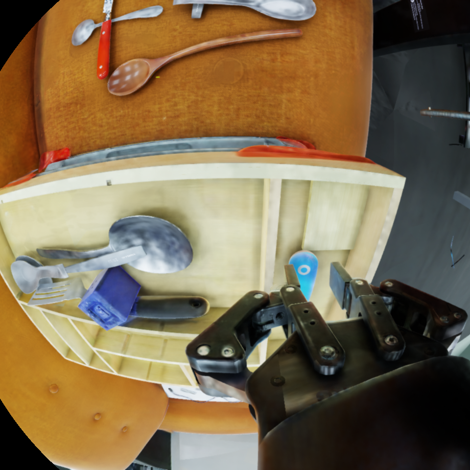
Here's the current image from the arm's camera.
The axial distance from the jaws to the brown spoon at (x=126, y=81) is 6 centimetres.
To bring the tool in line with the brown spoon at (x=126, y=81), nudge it left.
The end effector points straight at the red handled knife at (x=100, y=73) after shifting 23 centimetres left and 22 centimetres up.
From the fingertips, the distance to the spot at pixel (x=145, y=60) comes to 29 centimetres.
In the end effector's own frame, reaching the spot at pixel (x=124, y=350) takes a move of 21 centimetres left, 12 centimetres down and 1 centimetre forward.
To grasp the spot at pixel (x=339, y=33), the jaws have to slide right.
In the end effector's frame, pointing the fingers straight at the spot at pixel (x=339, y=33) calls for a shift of 6 centimetres right and 28 centimetres up.
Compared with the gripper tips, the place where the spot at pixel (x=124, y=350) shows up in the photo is lower.
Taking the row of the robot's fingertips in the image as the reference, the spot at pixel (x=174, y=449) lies below it.
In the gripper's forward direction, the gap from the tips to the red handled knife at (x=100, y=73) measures 4 centimetres.
